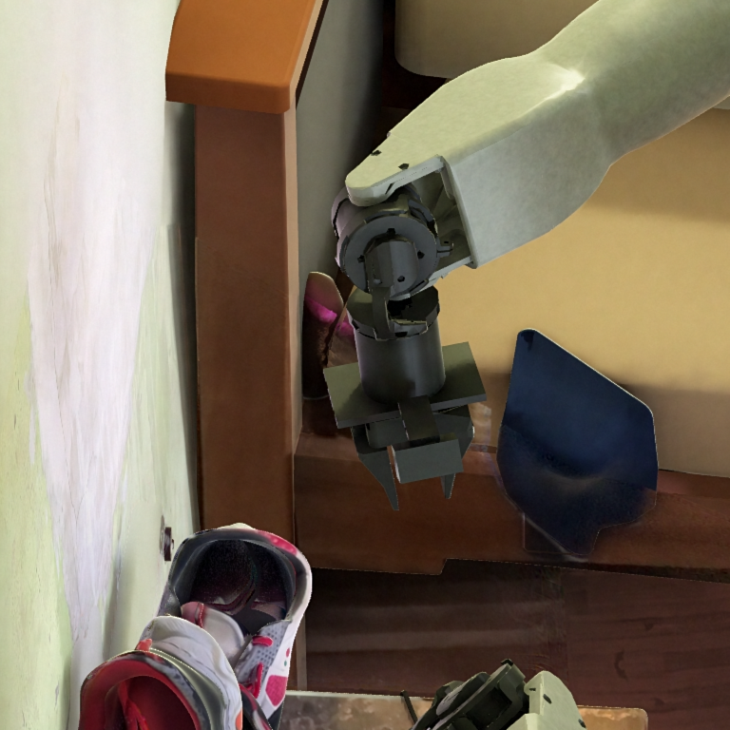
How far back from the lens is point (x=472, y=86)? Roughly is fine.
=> Approximately 1.9 m.
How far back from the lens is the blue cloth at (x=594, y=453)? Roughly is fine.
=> Approximately 2.7 m.
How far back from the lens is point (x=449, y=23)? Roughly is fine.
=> Approximately 3.0 m.
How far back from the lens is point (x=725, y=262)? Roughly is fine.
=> Approximately 2.8 m.
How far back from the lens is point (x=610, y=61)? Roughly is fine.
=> Approximately 1.9 m.
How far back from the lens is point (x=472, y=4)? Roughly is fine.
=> Approximately 3.0 m.
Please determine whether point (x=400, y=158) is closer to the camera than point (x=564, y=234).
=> Yes.
